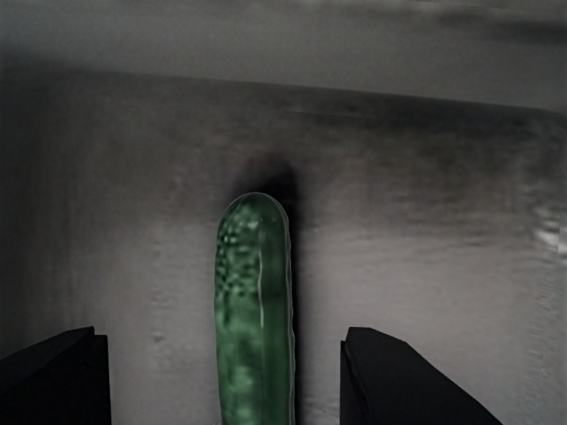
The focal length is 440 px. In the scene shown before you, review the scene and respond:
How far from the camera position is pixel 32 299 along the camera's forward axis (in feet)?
0.372

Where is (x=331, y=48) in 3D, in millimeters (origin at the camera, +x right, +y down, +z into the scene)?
(7, -22, 61)

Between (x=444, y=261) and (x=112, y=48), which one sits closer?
(x=112, y=48)

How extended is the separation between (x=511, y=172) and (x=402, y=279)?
4.0 centimetres

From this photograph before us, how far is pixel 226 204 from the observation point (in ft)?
0.389

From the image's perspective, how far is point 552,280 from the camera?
11.4cm

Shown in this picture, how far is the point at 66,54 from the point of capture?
8.3 cm

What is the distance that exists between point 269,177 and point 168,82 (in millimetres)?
34

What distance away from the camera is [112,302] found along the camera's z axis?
12.2 cm

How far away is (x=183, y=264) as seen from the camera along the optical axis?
12.0 centimetres

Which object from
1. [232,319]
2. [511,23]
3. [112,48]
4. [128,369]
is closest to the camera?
[511,23]

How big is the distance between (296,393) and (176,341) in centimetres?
3.6

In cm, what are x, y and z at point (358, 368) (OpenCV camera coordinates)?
(1.0, 2.2, 6.2)

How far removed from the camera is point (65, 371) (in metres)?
0.065

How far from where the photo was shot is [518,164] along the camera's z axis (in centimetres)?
11.4

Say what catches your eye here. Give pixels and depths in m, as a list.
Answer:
- green cucumber [252,262]: 0.101 m

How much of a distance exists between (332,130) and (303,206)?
0.021 m
